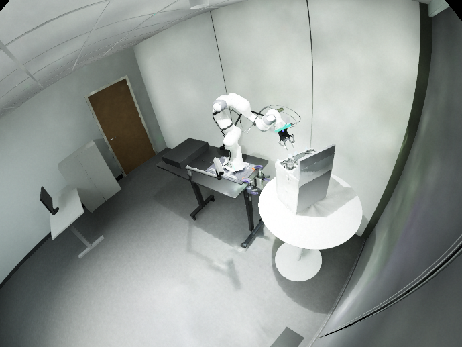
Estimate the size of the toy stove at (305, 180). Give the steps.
Actual size ≈ 46.3 cm
Opposite edges: (304, 149), (307, 207)
Size in pixels = sqrt((307 - 304)^2 + (207 - 149)^2) = 58 px
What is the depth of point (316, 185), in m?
1.400
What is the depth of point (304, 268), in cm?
214.6
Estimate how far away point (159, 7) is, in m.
1.058
